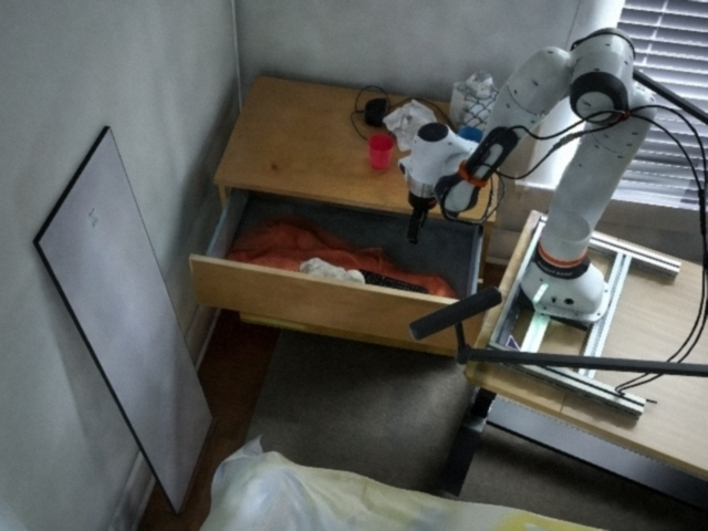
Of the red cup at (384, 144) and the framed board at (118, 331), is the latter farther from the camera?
no
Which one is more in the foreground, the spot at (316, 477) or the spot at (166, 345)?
the spot at (316, 477)
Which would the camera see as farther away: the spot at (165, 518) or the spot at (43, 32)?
the spot at (165, 518)
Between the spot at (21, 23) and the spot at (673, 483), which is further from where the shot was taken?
the spot at (673, 483)
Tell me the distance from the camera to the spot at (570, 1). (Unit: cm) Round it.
224 cm
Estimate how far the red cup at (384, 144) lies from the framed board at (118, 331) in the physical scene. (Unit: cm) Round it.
94 cm
